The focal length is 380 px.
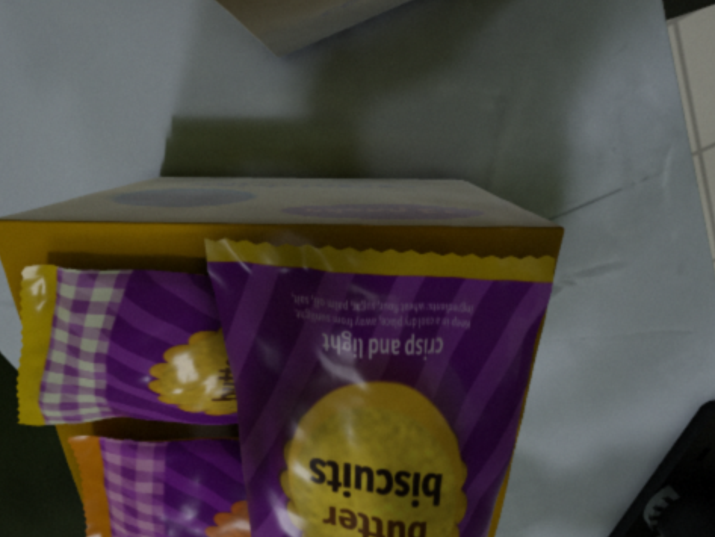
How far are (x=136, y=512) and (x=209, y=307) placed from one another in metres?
0.102

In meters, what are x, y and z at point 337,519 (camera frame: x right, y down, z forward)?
(-0.006, 0.080, 0.118)

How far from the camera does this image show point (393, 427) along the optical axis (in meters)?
0.106

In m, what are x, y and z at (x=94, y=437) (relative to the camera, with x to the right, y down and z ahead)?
(-0.103, 0.068, 0.143)

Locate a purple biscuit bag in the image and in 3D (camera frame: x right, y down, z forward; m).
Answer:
(136, 347), at (-0.070, 0.026, 0.118)

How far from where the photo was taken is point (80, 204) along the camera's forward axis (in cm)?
15.3

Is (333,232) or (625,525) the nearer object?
(333,232)

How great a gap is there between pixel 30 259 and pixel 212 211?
64mm

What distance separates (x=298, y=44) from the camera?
21.1cm

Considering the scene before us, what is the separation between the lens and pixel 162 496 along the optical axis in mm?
145

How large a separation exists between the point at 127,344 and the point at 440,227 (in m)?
0.107

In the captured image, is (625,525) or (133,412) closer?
(133,412)

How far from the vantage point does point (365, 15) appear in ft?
0.682

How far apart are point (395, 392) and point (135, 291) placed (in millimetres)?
87

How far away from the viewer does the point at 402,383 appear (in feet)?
0.339

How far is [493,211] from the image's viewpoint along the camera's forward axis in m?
0.154

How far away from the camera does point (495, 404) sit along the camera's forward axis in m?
0.111

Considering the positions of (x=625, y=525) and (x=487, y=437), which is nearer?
(x=487, y=437)
